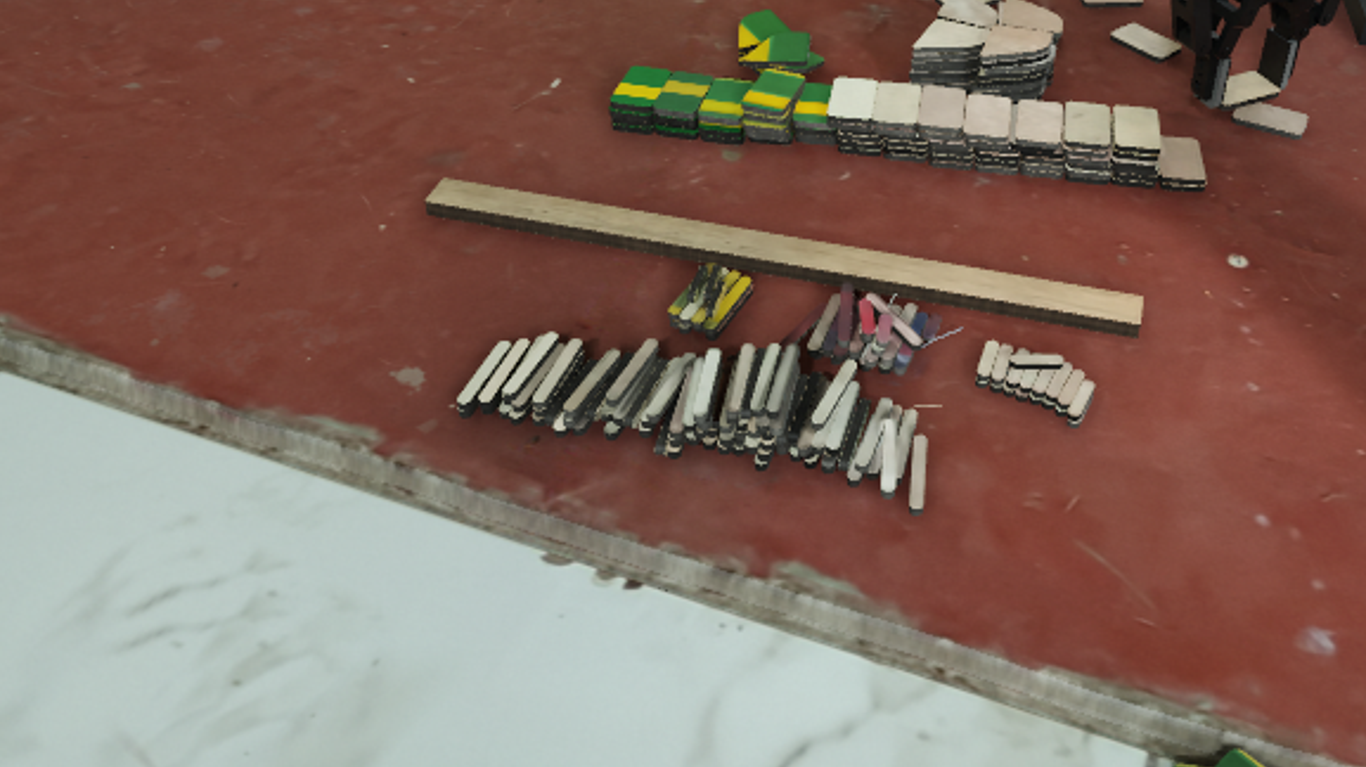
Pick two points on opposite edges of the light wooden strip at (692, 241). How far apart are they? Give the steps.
Actual size ≈ 42.0 cm
Endpoints: (426, 196), (1140, 317)
Size in pixels = √((1140 - 426)² + (317 - 196)²) = 724 px
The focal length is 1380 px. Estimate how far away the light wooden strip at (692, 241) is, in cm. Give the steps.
Depth = focal length × actual size / size in pixels = 1380 × 42.0 / 724 = 80.1 cm
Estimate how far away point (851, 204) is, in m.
0.844
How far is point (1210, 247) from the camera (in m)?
0.826
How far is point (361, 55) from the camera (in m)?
0.958
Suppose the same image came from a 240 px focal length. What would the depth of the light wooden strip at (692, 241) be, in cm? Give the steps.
Depth = focal length × actual size / size in pixels = 240 × 42.0 / 724 = 13.9 cm
